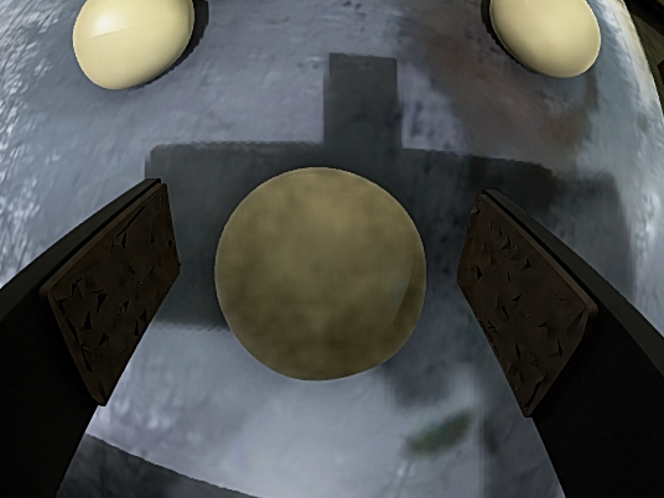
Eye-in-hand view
1. How far is the spot at (214, 206) displaced sideways from the gripper fingers (centimeters)?
Left: 3.7 centimeters.
2. Depth of the spot at (494, 135) from the viewer (centimeters)?
12.5 centimeters.
3. Is the gripper to the left of the spot at (494, 135) in the image? Answer yes or no.
Yes.
4. vertical gripper-frame offset to the spot at (494, 135) (centimeters)?
Up: 1.6 centimeters.
5. in gripper-cam coordinates, is the spot at (649, 295) an up move or a down move?
Down.
6. If I wanted my jaws lined up with the spot at (649, 295), how far would I slide sideways (centimeters)?
Right: 15.5 centimeters.
7. After going 7.8 centimeters forward, am I still short of the spot at (214, 206)? Answer yes or no.
No.
8. From the camera, how far is the spot at (649, 295) (centimeters)?
11.3 centimeters.
